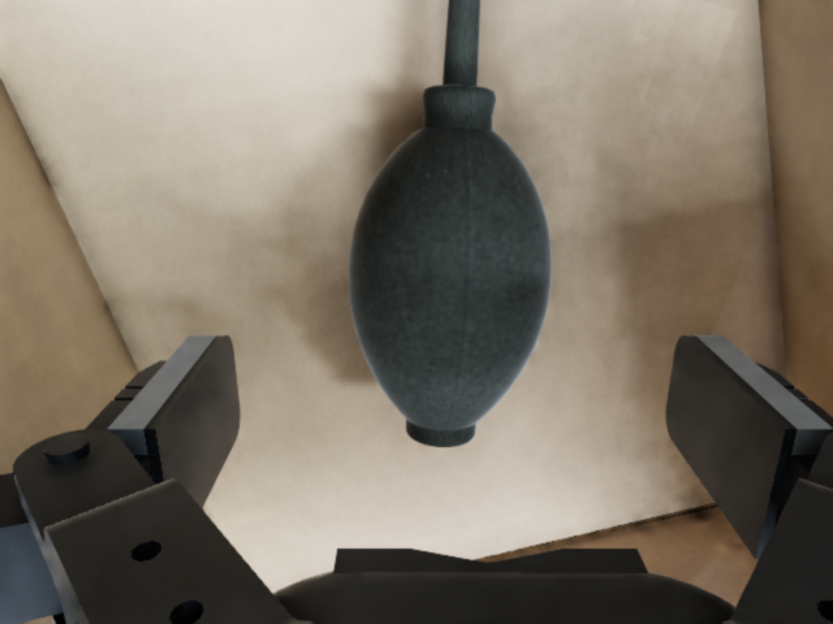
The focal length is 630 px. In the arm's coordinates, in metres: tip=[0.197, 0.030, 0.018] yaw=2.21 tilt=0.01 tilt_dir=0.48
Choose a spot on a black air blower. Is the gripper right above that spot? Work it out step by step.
Black air blower: at (439, 194)
Going straight down, the gripper lands at: (448, 333)
Gap right in the image ≈ -0.002 m
Gap up in the image ≈ 0.031 m
Image right, in the arm's axes = (cos(yaw), sin(yaw)) = (cos(2.21), sin(2.21)) = (-0.597, 0.803)
Image up, in the arm's axes = (-sin(yaw), cos(yaw)) = (-0.803, -0.597)
Move = gap right · image right + gap up · image up = -0.002 · (-0.597, 0.803) + 0.031 · (-0.803, -0.597) = (-0.024, -0.020) m
New position = tip + move = (0.197, 0.030) + (-0.024, -0.020) = (0.173, 0.010) m
Length of the move = √((-0.024)² + (-0.020)²) = 0.031 m
Lined up (within 0.02 m)? 0.031 ≥ 0.02, so no
